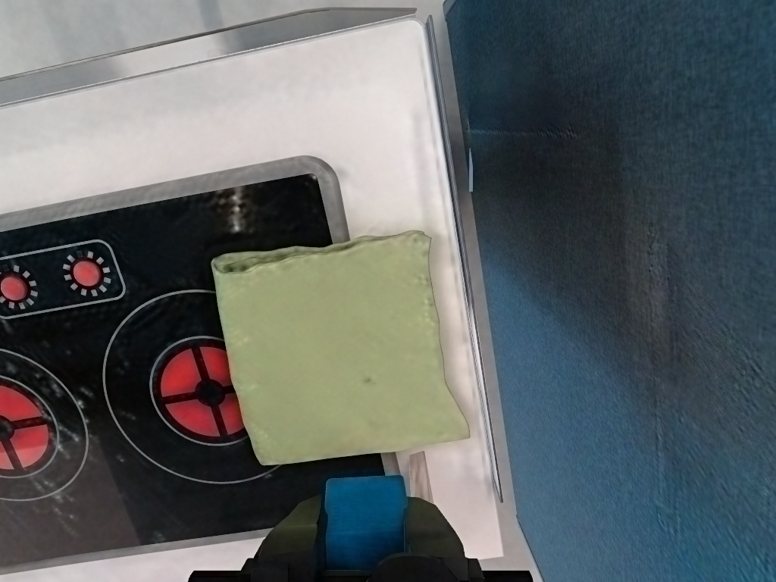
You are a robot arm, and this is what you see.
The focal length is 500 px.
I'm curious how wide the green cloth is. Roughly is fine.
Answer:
10 cm
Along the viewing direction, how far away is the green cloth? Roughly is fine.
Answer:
24 cm
